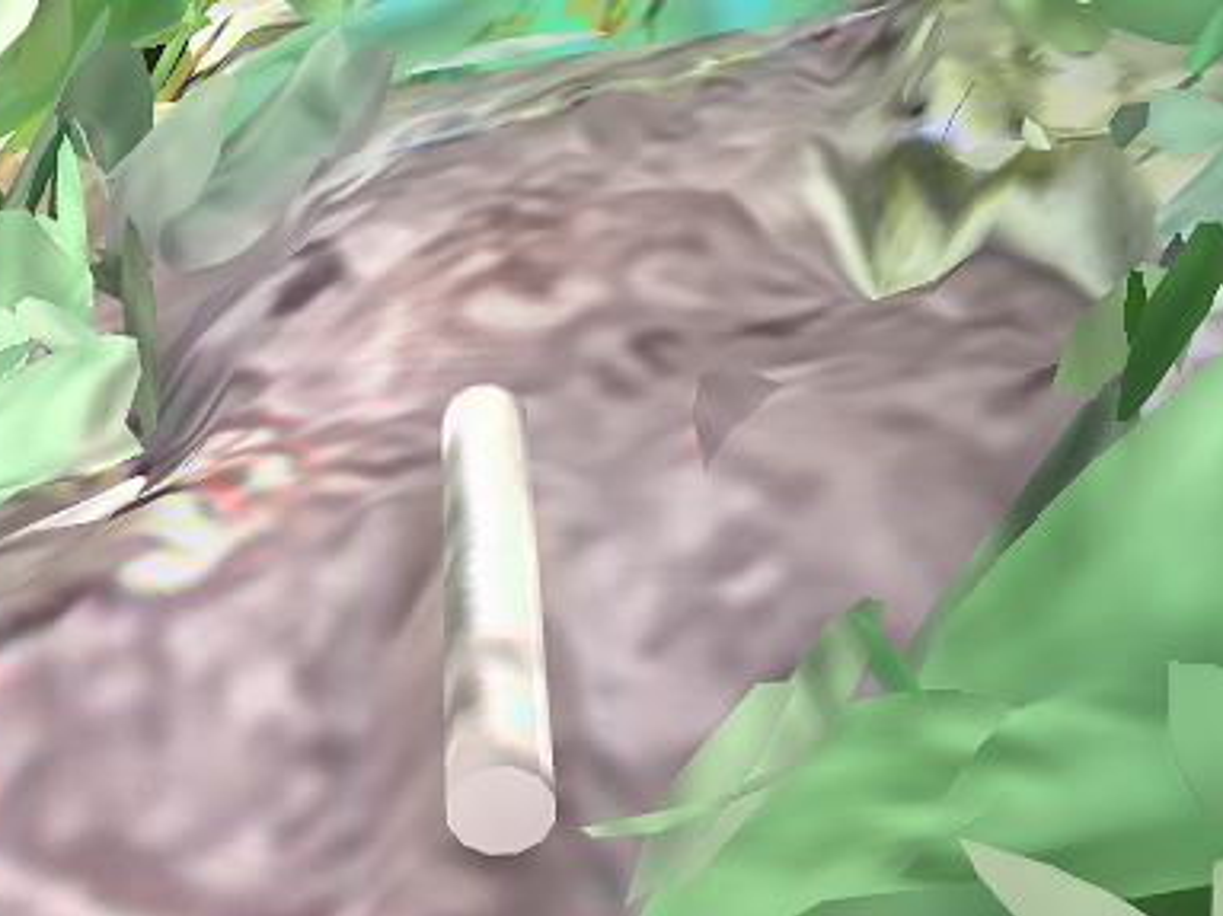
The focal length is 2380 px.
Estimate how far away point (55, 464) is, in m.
0.414
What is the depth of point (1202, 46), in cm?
37.0
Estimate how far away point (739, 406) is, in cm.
37.7
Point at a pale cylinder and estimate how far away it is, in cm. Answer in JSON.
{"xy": [480, 630], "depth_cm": 31.0}
